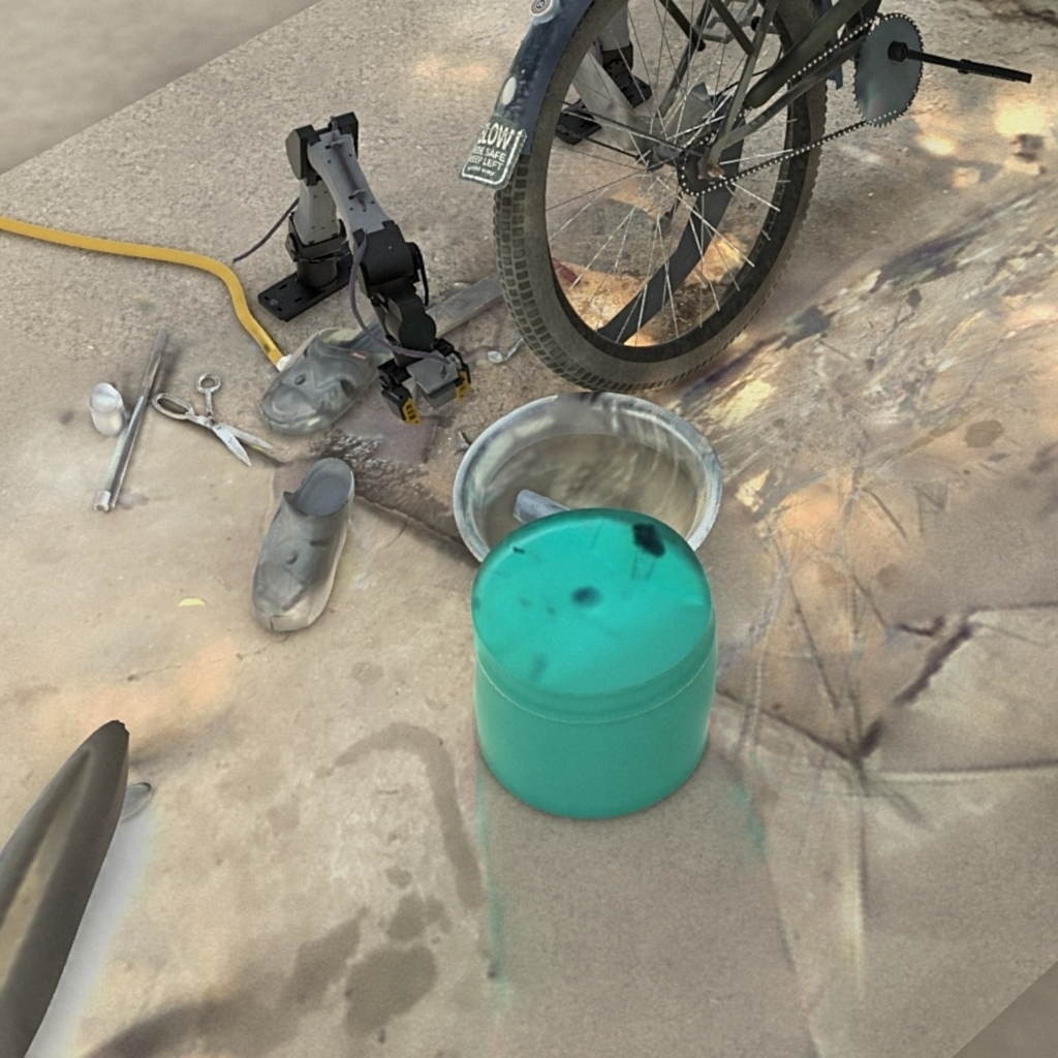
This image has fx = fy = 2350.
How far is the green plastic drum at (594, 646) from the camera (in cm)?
309.1
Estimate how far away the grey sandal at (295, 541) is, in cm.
349.4
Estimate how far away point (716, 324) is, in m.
3.60
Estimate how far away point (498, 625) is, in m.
2.96
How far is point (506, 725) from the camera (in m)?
3.02
